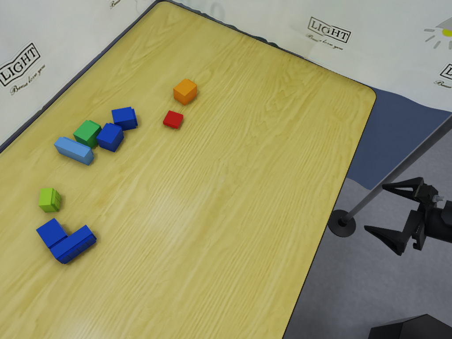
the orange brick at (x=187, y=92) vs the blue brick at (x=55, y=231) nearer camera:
The blue brick.
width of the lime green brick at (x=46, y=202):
4 cm.
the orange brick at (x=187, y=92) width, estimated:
5 cm.
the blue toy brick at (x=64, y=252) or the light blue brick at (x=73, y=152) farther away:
The light blue brick.
